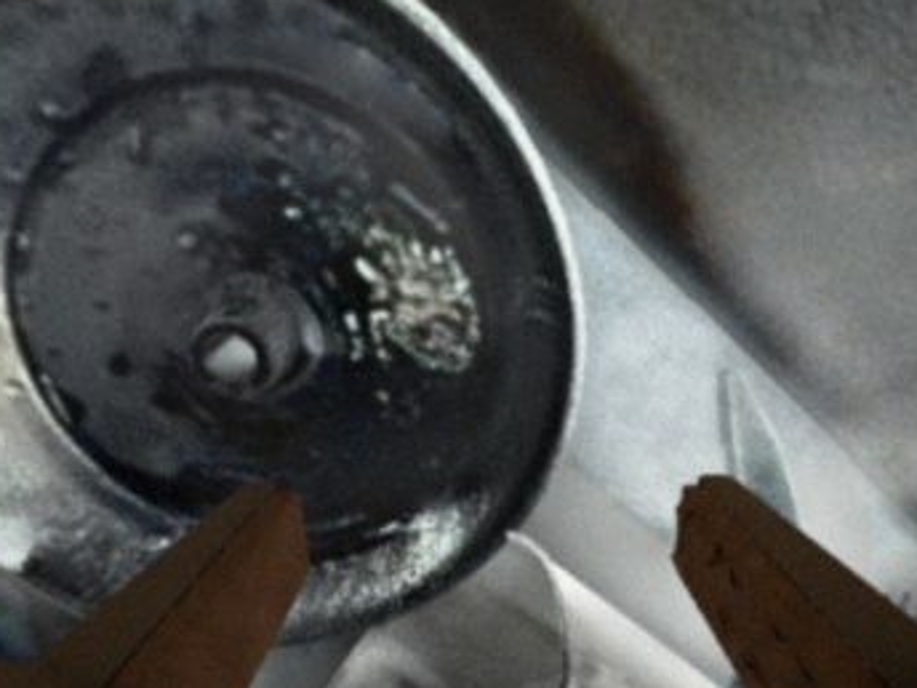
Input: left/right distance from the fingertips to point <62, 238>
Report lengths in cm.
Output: left by 12cm
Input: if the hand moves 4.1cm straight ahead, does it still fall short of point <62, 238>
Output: yes
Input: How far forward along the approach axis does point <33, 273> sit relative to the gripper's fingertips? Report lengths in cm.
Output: 10cm
